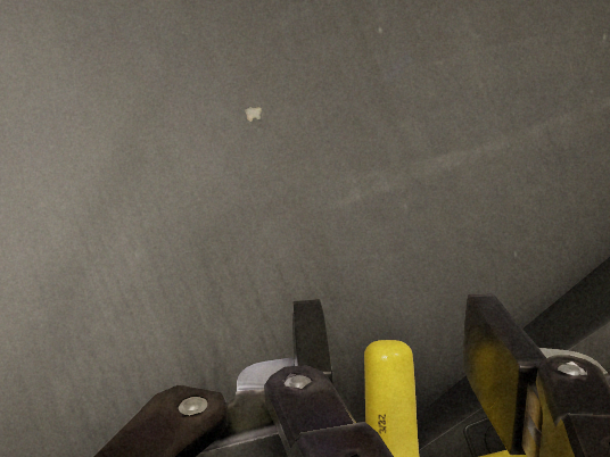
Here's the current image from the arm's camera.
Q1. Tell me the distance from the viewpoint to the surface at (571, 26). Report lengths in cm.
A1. 24.6cm

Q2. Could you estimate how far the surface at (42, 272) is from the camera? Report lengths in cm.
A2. 18.5cm

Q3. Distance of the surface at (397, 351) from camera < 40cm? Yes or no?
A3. yes

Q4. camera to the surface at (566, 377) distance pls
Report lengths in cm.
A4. 11.8cm

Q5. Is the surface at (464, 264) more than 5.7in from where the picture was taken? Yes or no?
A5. yes

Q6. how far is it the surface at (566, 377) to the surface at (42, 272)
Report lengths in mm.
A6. 137mm

